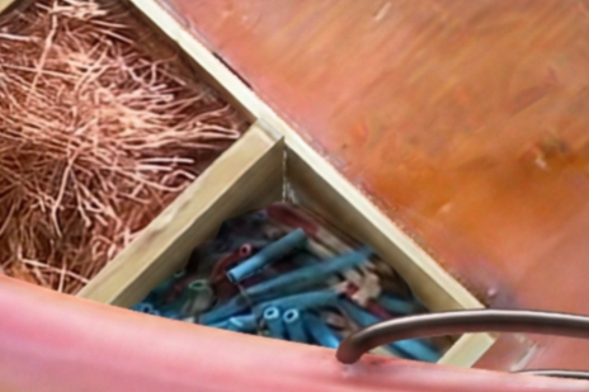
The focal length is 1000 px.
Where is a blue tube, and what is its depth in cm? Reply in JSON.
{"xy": [295, 235], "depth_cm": 22.3}
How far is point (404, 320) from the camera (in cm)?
7.2
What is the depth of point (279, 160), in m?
0.226
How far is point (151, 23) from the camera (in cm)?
22.6
